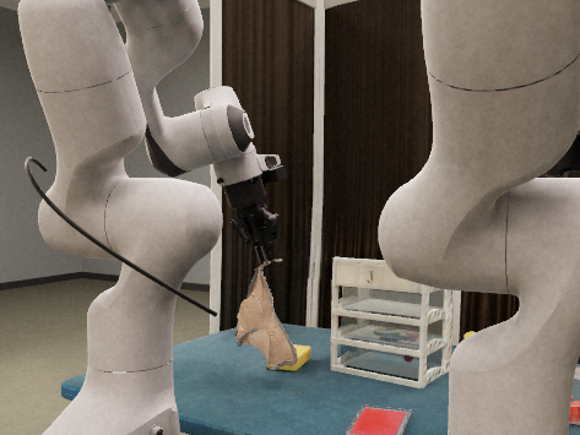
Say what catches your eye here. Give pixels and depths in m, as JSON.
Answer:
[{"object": "organizer", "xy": [415, 325], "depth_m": 1.161}, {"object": "towel", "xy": [265, 338], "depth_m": 1.199}]

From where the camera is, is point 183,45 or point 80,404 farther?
point 183,45

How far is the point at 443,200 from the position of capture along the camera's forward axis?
1.640ft

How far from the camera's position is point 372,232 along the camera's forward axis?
6.237ft

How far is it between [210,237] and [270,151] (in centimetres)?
108.6

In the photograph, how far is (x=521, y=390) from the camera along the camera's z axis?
1.677ft

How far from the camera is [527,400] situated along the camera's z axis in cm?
51.1

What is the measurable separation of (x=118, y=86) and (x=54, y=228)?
8.67 inches

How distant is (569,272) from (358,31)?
1.557 m

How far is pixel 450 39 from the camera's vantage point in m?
0.397

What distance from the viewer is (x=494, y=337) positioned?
541 mm

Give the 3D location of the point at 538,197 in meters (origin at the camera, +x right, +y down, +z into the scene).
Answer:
(0.215, -0.017, 0.511)

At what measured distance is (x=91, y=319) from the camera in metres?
0.789

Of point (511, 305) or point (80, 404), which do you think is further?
point (511, 305)

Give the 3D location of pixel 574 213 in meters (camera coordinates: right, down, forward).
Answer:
(0.237, -0.003, 0.491)

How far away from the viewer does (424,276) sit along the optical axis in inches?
22.11

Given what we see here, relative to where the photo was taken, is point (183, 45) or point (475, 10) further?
point (183, 45)

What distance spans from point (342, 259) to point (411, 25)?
0.886 meters
